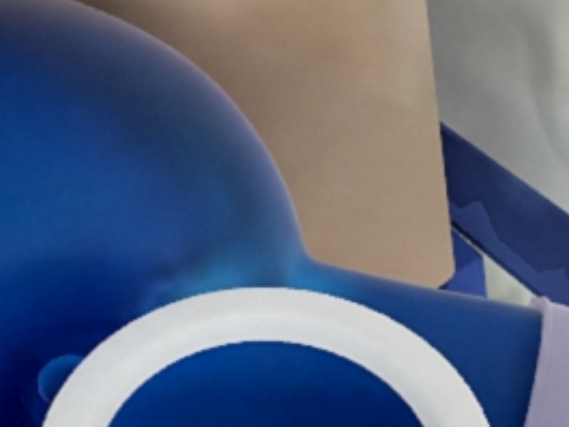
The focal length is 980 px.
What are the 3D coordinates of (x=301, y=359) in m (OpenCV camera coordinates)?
(0.003, 0.022, 0.149)

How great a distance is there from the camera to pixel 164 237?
0.620 ft

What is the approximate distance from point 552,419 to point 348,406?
0.06m

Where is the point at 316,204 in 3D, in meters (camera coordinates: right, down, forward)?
(0.011, -0.003, 0.348)

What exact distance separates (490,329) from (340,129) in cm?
13.4

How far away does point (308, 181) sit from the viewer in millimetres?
339

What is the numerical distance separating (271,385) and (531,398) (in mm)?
71

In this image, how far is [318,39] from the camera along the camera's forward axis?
30.5cm

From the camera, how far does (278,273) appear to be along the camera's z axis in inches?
8.31

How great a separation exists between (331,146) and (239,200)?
13.2cm

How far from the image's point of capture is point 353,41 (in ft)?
1.03

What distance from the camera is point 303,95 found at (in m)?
0.32

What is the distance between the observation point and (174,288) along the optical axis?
0.617 ft

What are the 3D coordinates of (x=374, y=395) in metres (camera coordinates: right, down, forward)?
(0.014, 0.028, 0.148)

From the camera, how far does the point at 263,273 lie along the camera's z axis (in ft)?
0.68

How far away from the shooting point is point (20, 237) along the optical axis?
0.576 ft
